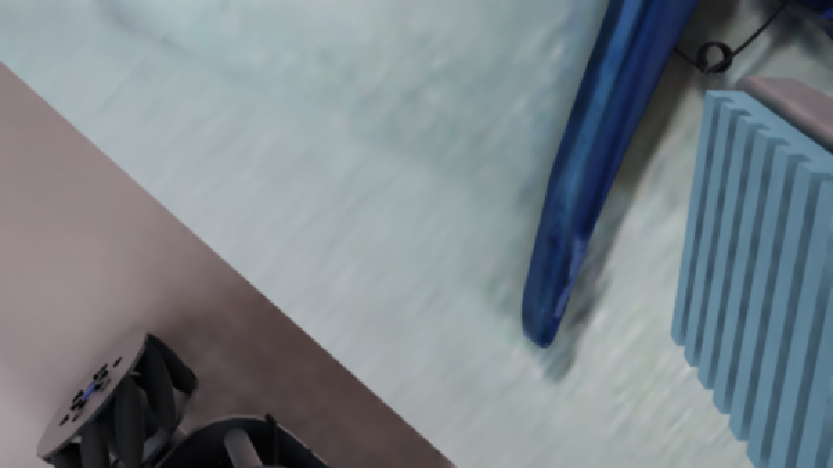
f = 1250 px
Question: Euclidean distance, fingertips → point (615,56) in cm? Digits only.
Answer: 28.8

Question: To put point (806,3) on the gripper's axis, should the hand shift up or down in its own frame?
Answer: down

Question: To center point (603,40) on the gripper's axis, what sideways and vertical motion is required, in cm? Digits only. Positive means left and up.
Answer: -8.5, -3.8

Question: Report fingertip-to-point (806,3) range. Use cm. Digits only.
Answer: 32.6

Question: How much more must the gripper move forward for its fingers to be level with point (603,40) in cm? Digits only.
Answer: 28.1

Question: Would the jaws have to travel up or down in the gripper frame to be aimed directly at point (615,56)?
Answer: down

